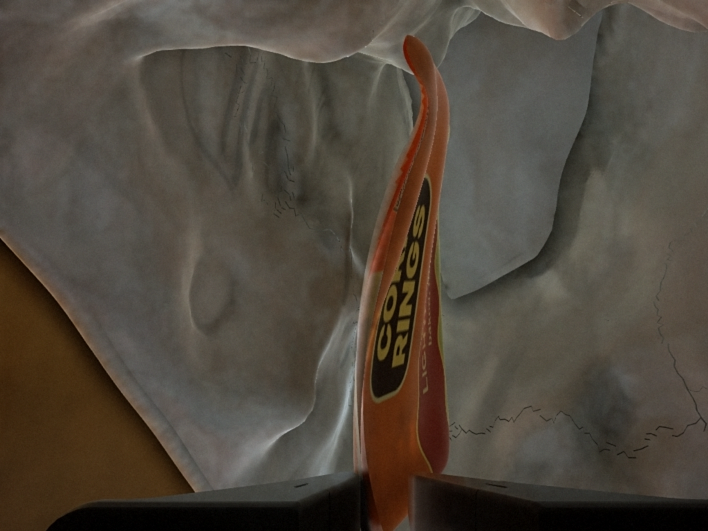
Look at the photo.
Which is closer: the point at <7, 81>, the point at <93, 462>? Answer in a sentence. Between the point at <7, 81> and the point at <93, 462>, the one that comes first in depth is the point at <7, 81>.
How far does the orange packet at <415, 401> lie from the point of view of this shot? Answer in a sentence. Relative to the camera, the orange packet at <415, 401> sits at a depth of 164 mm.
What's the depth to the point at <485, 88>? Tell me briefly. The camera depth at the point at <485, 88> is 299 mm.
Which one is closer to the lens, the point at <220, 228> or the point at <397, 115>, in this image? Answer in a sentence. Of the point at <220, 228> and the point at <397, 115>, the lower depth value goes to the point at <220, 228>.
what is the distance from camera to the point at <398, 155> minus the distance to the point at <305, 206>
Answer in a sentence. From the viewpoint, the point at <398, 155> is farther than the point at <305, 206> by approximately 60 mm.
Work out how far the point at <305, 206> is from the orange packet at <415, 401>. Answer in a sentence. The segment joining the point at <305, 206> and the orange packet at <415, 401> has a length of 87 mm.
